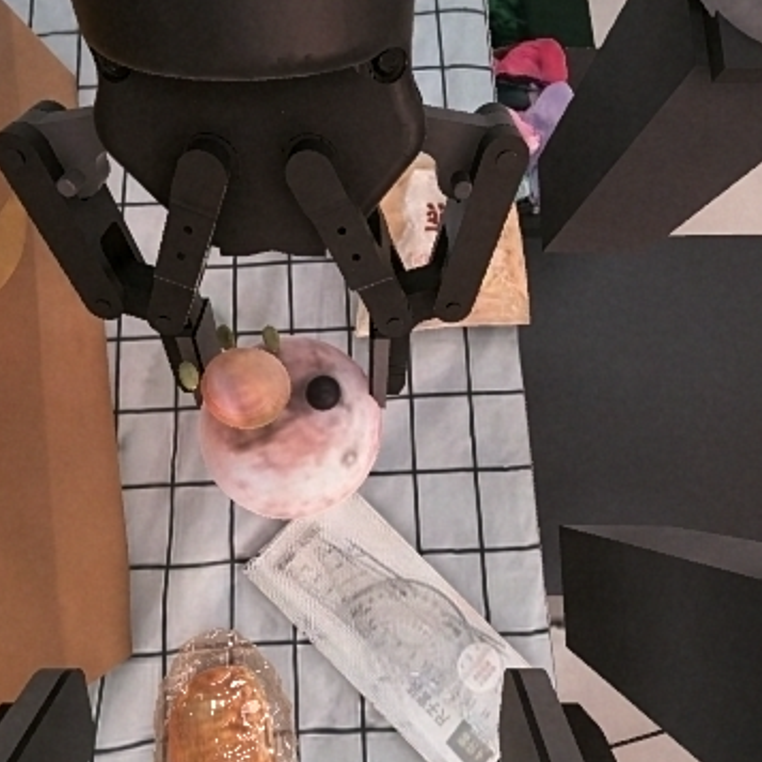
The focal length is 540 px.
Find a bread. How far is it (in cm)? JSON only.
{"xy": [210, 696], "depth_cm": 27.6}
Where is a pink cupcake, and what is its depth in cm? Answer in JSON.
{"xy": [310, 423], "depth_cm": 18.5}
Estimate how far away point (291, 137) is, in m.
0.134
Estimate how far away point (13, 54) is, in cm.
33.0
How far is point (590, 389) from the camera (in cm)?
90.9
